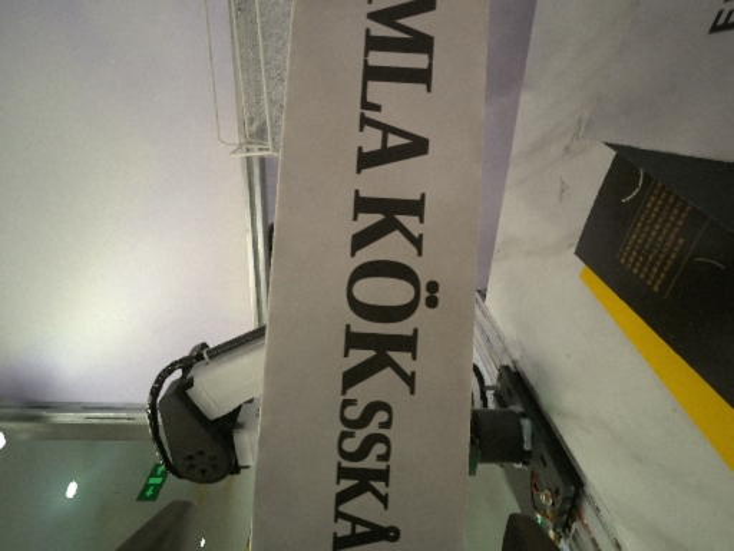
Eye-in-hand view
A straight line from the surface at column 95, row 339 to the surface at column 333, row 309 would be 0.888 m long.
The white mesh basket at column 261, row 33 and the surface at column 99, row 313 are 0.586 m apart.
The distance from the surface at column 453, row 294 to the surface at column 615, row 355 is 0.361 m.
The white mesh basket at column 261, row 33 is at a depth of 0.460 m.
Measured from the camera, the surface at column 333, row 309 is 0.071 m away.
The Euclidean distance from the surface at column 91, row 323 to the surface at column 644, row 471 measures 0.853 m.
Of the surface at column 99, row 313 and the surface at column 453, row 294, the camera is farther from the surface at column 99, row 313.
